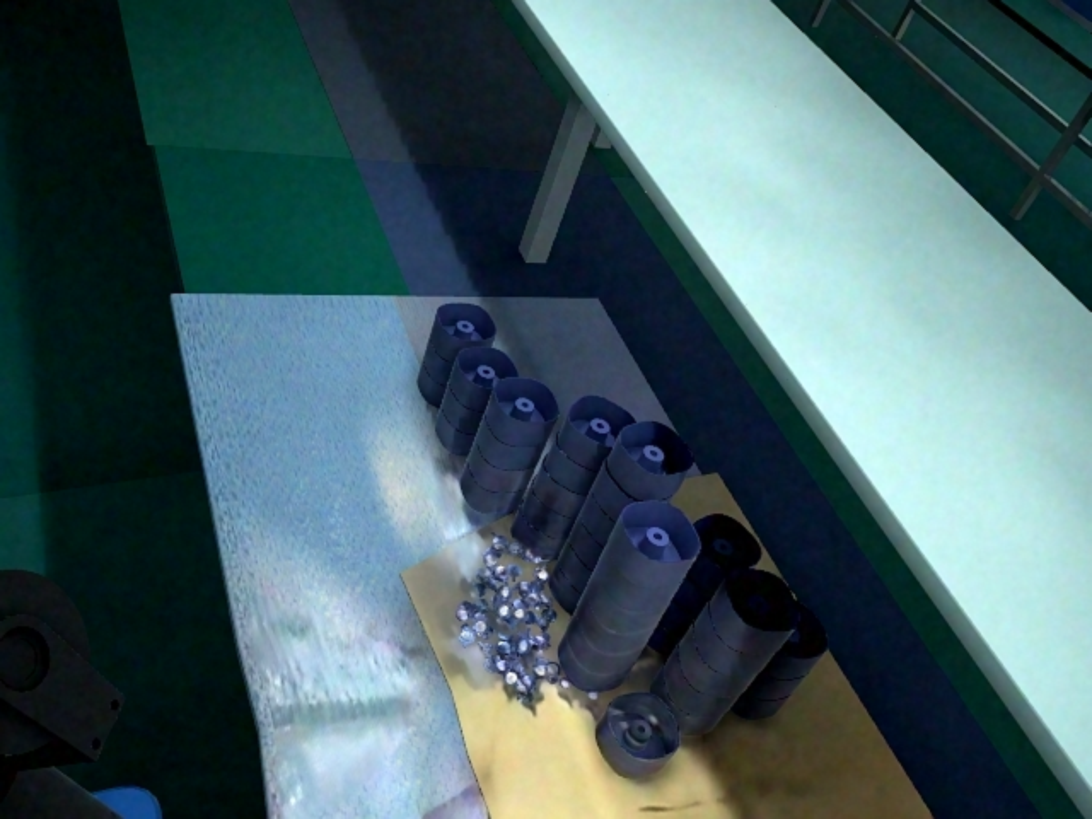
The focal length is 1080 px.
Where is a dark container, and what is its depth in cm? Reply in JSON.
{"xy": [628, 739], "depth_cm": 118.4}
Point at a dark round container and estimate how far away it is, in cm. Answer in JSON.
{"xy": [656, 454], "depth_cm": 119.4}
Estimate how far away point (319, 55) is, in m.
2.201
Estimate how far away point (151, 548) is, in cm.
209.8
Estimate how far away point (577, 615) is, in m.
1.199
